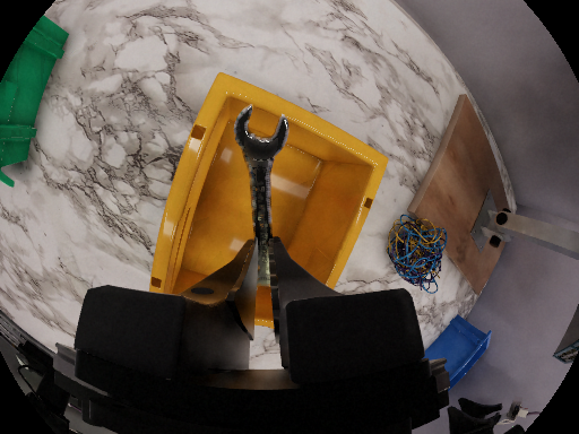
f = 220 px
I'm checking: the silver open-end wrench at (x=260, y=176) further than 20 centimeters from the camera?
No
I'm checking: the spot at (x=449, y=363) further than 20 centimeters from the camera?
Yes
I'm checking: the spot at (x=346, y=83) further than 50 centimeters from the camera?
No
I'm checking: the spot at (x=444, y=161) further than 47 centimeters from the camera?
No
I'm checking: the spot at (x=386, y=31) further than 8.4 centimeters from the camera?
Yes
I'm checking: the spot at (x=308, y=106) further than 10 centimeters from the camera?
Yes
